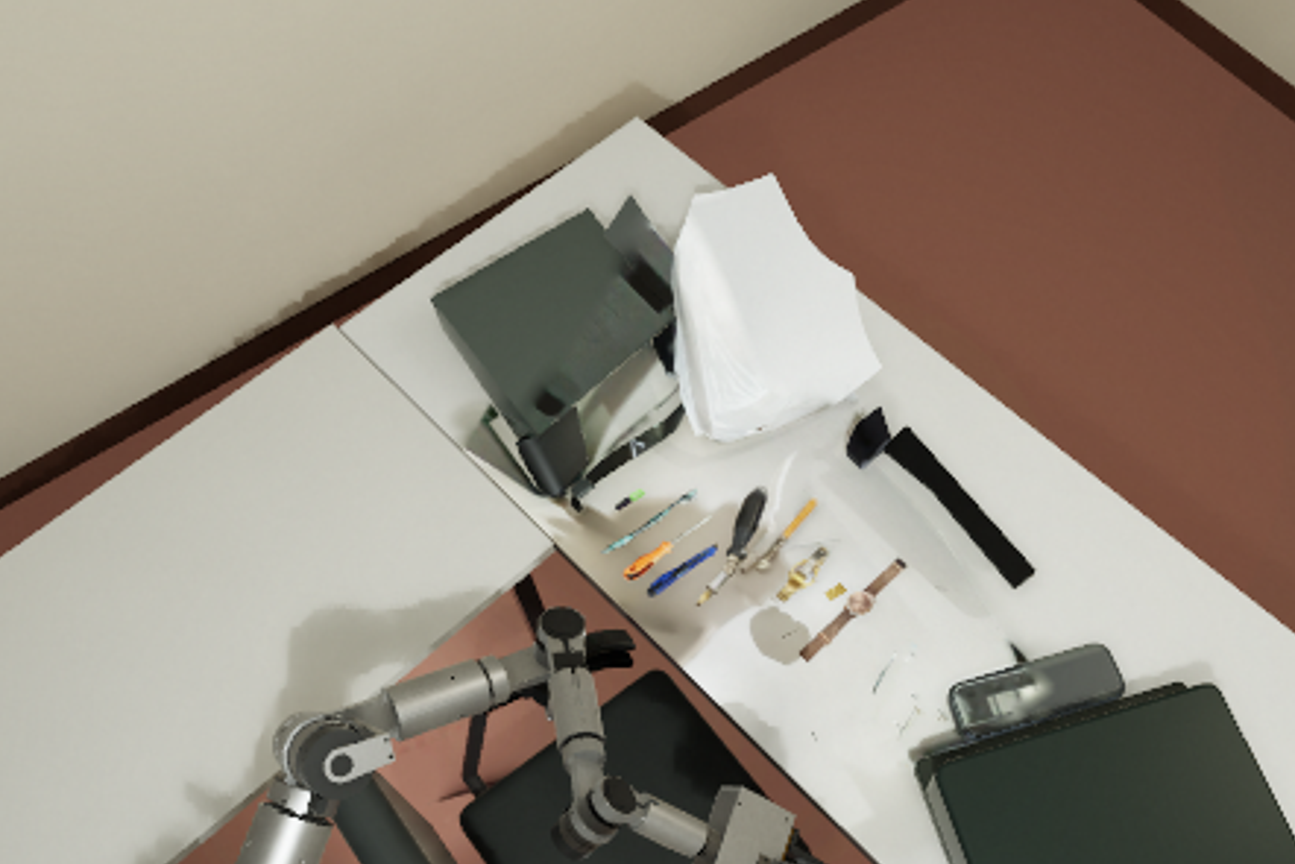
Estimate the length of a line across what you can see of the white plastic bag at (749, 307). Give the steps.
Real size ~ 30.8 cm
Edges: (677, 331), (852, 274)
Size in the image = sqrt((852 - 677)**2 + (331 - 274)**2) = 184 px
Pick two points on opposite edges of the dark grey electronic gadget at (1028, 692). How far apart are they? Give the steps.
Real size ~ 25.7 cm
Edges: (955, 715), (1119, 666)
Size in the image = sqrt((1119 - 955)**2 + (715 - 666)**2) = 171 px
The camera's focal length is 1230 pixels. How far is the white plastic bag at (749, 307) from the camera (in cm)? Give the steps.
Distance from the camera = focal length * real size / size in the image = 1230 * 30.8 / 184 = 205.9 cm
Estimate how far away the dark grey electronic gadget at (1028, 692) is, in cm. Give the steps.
Distance from the camera = focal length * real size / size in the image = 1230 * 25.7 / 171 = 184.9 cm
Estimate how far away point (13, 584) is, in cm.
193.8
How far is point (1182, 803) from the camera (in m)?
1.619
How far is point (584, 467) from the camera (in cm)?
200.7
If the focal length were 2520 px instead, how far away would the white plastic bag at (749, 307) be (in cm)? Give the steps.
Distance from the camera = focal length * real size / size in the image = 2520 * 30.8 / 184 = 421.8 cm
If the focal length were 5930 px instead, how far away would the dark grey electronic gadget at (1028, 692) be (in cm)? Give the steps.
Distance from the camera = focal length * real size / size in the image = 5930 * 25.7 / 171 = 891.2 cm
